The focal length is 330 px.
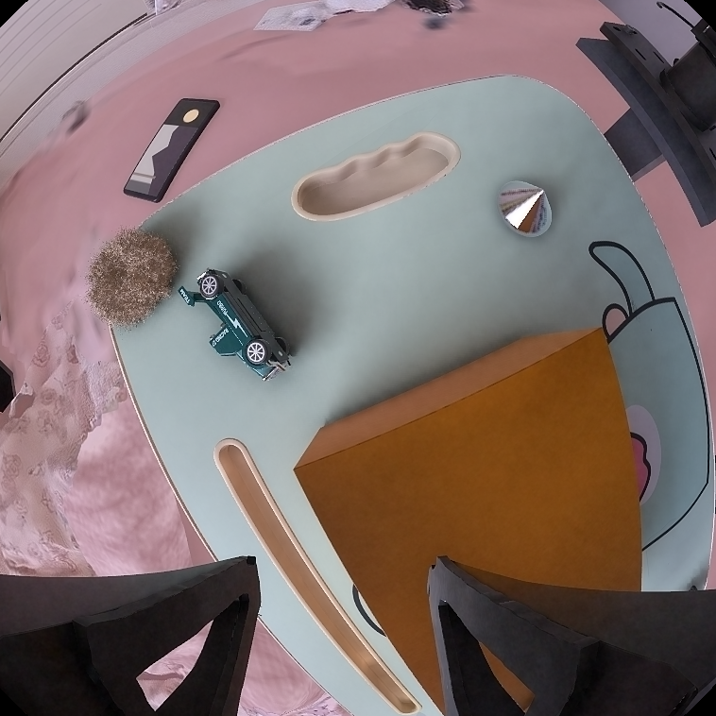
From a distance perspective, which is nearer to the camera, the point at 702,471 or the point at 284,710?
the point at 702,471

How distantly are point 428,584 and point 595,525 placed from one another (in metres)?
0.085

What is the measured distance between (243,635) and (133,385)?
7.01 inches

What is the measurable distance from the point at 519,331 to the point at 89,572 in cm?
58.7

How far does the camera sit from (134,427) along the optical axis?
35.3 cm

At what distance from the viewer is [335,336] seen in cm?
17.8

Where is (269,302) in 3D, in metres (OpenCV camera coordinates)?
(-0.049, -0.031, 0.179)

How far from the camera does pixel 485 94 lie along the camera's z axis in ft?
0.574

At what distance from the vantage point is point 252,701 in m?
0.271

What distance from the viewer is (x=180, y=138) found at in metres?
0.317

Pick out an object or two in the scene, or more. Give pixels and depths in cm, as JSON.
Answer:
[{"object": "toy car", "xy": [239, 320], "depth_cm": 15.2}, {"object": "shiny striped cone", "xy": [517, 209], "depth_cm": 16.2}, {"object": "phone", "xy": [186, 113], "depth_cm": 31.8}, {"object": "fuzzy brown ball", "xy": [122, 271], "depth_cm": 16.6}]

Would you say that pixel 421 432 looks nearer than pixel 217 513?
Yes

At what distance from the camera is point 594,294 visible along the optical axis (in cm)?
17.3

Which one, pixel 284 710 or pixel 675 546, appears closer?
pixel 675 546

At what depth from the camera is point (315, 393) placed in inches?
7.01

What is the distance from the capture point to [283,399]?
7.03 inches

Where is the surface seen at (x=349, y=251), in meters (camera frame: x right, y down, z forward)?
(-0.004, -0.058, 0.178)

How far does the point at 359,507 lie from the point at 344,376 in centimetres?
8.2
